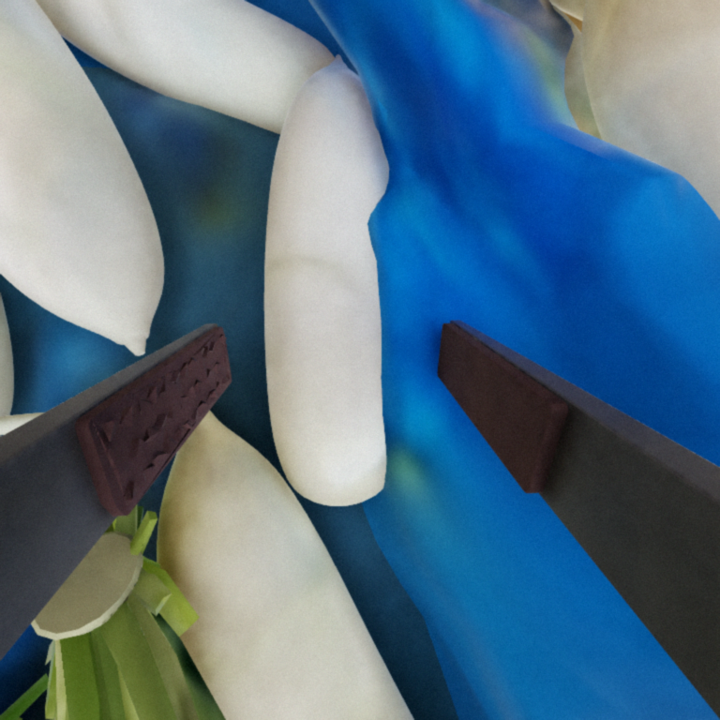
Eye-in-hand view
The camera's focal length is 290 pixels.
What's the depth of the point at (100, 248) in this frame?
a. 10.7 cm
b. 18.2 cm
a
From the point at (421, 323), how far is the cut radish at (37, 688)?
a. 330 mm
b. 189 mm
b
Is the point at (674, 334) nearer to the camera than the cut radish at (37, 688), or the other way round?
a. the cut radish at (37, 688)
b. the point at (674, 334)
b
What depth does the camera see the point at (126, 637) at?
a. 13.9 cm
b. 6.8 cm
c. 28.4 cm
b
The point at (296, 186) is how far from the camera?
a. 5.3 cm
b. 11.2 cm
b
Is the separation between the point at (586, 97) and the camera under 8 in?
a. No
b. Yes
b
